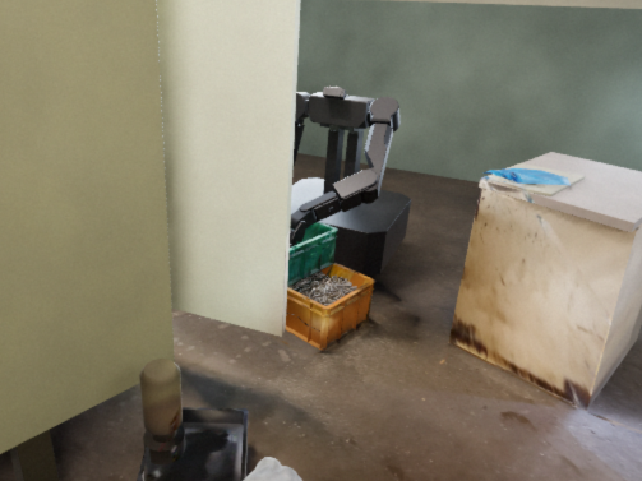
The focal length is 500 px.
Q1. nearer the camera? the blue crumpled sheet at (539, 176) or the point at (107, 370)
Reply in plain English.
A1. The nearer one is the point at (107, 370).

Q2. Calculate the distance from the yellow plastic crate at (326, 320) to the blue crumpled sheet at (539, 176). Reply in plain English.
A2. roughly 0.83 m

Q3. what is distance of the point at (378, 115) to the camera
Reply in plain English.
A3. 2.08 m from the camera.

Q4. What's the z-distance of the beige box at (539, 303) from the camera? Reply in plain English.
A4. Approximately 1.64 m.

